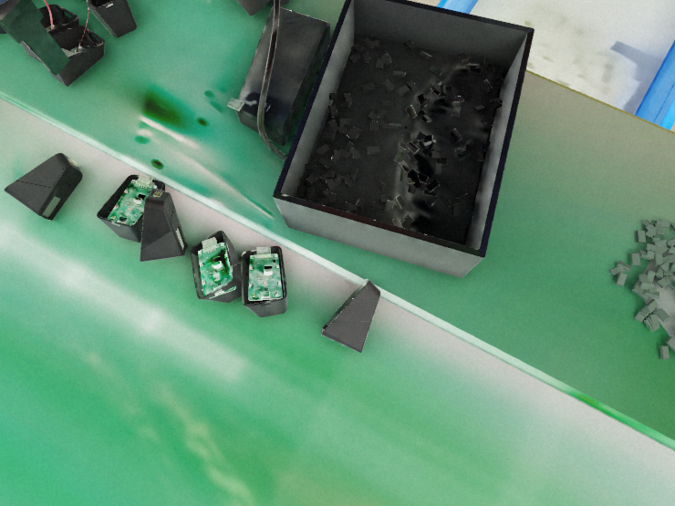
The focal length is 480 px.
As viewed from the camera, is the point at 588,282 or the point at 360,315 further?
the point at 588,282

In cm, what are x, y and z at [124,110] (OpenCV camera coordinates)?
(-23.4, -15.6, 52.5)

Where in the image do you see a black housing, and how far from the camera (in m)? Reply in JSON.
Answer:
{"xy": [111, 7], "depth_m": 0.519}

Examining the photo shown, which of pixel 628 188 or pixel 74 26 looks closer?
pixel 628 188

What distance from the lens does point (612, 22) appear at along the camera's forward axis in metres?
0.856

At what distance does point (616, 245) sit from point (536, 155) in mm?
119

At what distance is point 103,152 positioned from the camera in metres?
0.521

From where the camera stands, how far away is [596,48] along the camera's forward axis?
2.756 feet

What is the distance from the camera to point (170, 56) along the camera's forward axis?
0.543m

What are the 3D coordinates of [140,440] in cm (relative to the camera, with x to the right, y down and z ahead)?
(-18.2, 17.3, 44.3)

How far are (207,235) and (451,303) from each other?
254mm

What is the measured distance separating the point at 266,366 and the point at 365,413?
0.335 feet

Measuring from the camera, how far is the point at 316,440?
44.0cm

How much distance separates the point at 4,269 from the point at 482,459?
0.503 metres

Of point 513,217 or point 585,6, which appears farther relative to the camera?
point 585,6

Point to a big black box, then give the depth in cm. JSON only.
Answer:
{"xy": [390, 101], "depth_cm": 46.9}

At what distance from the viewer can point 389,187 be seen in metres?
0.449

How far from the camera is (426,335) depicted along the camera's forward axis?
463 millimetres

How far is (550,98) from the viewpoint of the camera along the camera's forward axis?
1.699 feet
